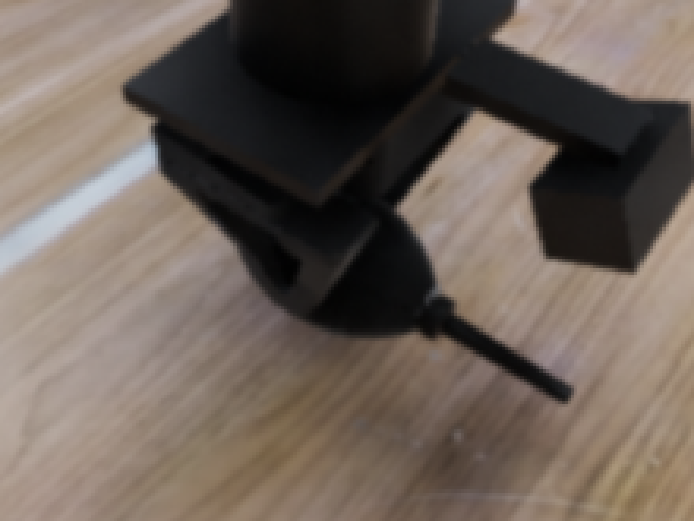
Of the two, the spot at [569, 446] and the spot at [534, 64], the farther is the spot at [569, 446].
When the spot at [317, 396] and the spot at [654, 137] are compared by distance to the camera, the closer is the spot at [654, 137].
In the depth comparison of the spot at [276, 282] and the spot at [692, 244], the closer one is the spot at [276, 282].
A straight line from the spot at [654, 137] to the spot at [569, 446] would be 0.162 m long.
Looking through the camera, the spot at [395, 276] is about 0.299 m away.
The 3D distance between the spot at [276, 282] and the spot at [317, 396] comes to 0.075 m.
